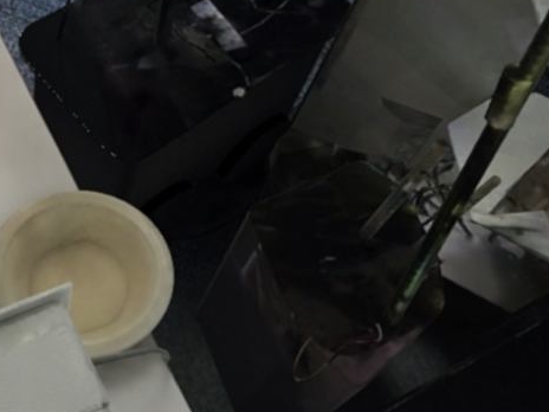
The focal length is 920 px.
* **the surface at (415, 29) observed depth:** 1.38 meters
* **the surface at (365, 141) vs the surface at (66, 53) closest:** the surface at (66, 53)
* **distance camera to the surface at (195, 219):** 1.69 meters
